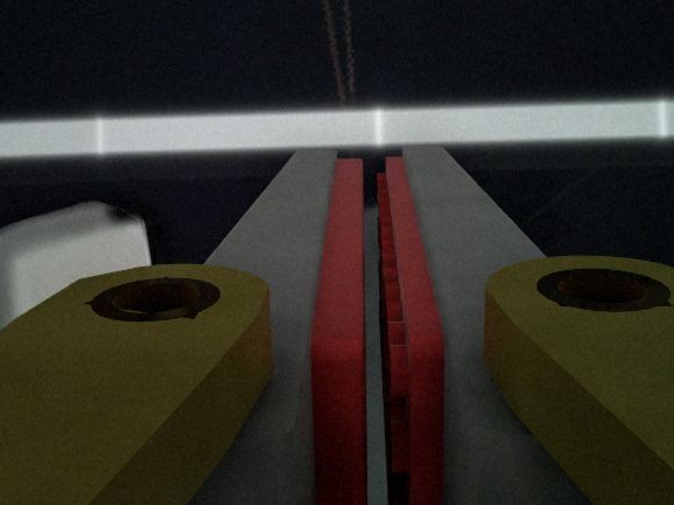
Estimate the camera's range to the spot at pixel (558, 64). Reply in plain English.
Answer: Estimated at 123 millimeters.
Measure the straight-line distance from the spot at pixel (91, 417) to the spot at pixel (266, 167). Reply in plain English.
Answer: That's roughly 94 millimeters.
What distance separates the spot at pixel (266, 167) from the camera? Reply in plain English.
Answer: Around 124 millimeters.
